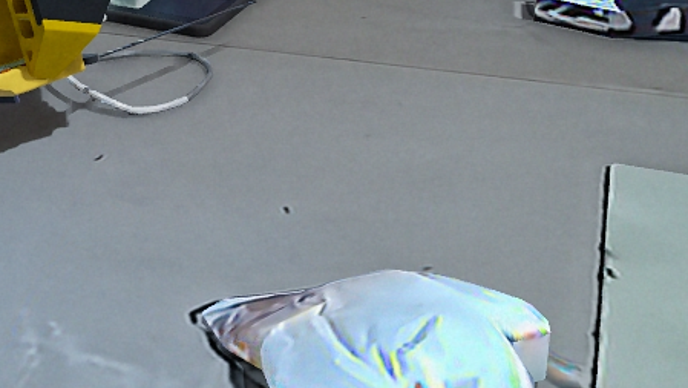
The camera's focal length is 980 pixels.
Measured from the camera, the white charging cable at <183, 52> is 64.0 centimeters away.
The distance of the spot at pixel <651, 313> from the white charging cable at <183, 52> is about 35.0 centimeters.
Measured in 3D, the distance from the spot at pixel <491, 373> to the spot at pixel <388, 356> is 3.7 centimeters.
The 3D distance between the spot at pixel <327, 361> and the spot at pixel <127, 51> comes to 35.0 centimeters.
